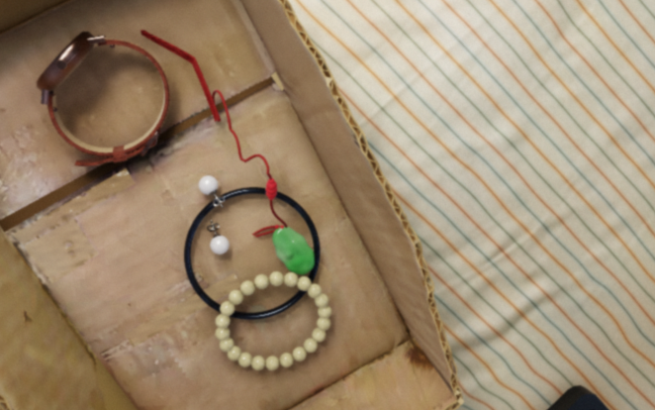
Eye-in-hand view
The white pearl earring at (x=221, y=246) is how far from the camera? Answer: 10.1 in
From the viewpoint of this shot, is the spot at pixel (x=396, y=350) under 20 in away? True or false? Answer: True
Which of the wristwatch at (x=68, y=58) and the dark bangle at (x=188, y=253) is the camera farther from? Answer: The dark bangle
